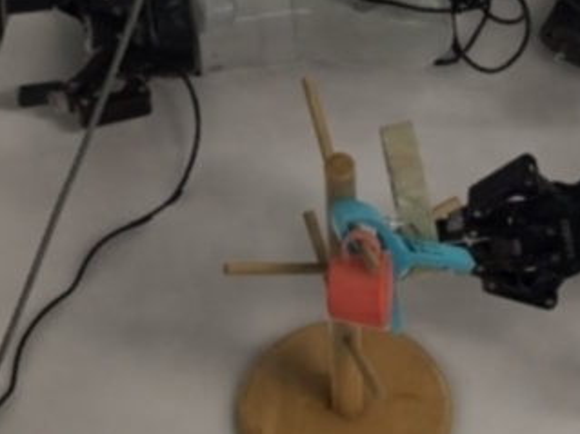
**how far apart the beige tape roll at [415, 200] and the black travel plug adapter at [559, 31]**
It's about 0.41 metres.

**how far apart the spot at [535, 39] and the wooden stand at [299, 404]**
It's about 0.39 metres.

**how far apart the spot at [484, 0] and the spot at [457, 175]**
It's about 0.14 metres.

**how far apart the spot at [488, 182] and the spot at [255, 324]**
It's about 0.30 metres.

**how far apart the spot at [270, 425] and the spot at [84, 15]**
It's about 0.40 metres.

**How far back from the lens is the black travel plug adapter at [559, 31]?**
That's 4.78 metres.

**So how far away from us is the beige tape roll at [415, 200] in this picture?**
About 4.41 metres.

